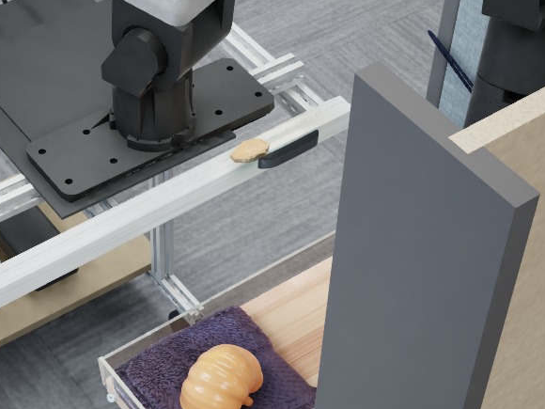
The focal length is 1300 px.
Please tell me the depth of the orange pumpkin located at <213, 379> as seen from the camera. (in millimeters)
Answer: 838mm
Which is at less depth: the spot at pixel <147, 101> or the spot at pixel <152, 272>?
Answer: the spot at pixel <147, 101>
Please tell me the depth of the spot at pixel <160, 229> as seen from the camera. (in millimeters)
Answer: 1484mm
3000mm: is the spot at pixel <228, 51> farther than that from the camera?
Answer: no
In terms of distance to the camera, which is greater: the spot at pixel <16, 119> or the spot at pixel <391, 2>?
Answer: the spot at pixel <391, 2>
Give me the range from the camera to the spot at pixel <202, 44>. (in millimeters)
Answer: 941mm
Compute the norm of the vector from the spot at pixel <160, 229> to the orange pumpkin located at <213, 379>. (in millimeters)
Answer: 658mm
